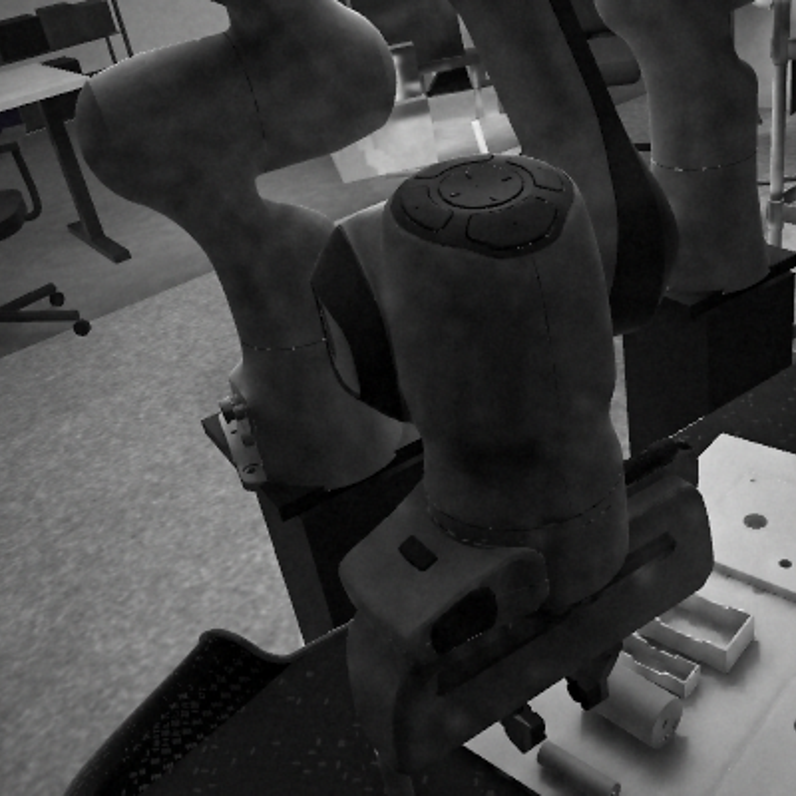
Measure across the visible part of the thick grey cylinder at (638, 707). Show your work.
Actual span ≈ 3.3 cm
Endpoints: (626, 729), (653, 682)
Span in the image = √((653 − 626)² + (729 − 682)²) = 54 px
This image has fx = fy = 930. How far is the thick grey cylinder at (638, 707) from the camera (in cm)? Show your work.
Depth = focal length × actual span ÷ span in the image = 930 × 3.3 ÷ 54 = 56.8 cm
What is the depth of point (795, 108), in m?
1.877
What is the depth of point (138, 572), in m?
2.108
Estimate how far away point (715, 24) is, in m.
0.885
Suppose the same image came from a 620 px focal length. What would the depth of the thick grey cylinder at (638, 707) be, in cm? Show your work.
Depth = focal length × actual span ÷ span in the image = 620 × 3.3 ÷ 54 = 37.9 cm
